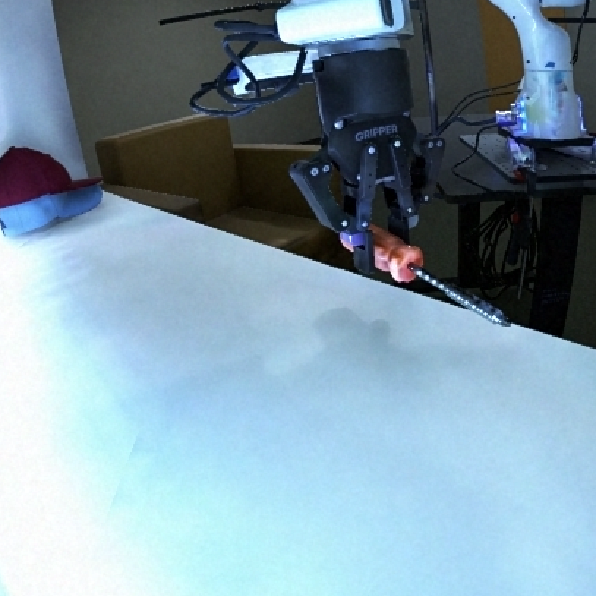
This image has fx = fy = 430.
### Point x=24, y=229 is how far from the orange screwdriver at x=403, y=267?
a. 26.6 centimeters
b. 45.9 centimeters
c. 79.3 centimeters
c

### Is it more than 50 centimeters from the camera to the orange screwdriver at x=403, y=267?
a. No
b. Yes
a

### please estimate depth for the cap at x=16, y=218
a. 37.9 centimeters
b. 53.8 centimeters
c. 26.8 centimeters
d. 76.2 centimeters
d

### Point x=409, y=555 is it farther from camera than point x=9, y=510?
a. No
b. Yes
a

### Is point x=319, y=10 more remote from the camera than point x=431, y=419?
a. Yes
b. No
b

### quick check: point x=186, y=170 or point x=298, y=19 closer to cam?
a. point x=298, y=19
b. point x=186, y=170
a

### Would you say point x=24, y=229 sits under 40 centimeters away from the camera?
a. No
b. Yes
a

